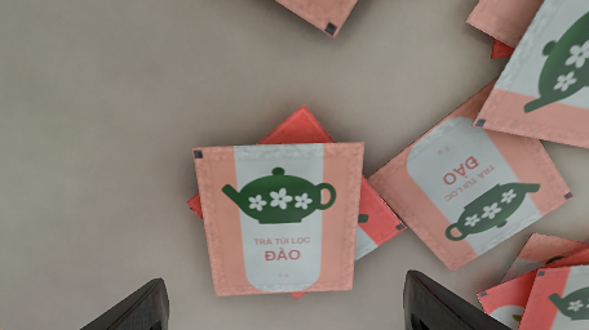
fingertips to the pink tea packet at (289, 197) under 7.5 cm?
a: No
b: Yes
Answer: b
Which side would I find the surface at (558, 239) on relative to my fingers, left or right?
a: right
b: left
Answer: a
How far does the arm still need to advance before the fingertips are even with the surface at (558, 239)?
a: 8.4 cm
b: 2.7 cm
c: 4.8 cm
d: 14.7 cm
Answer: c
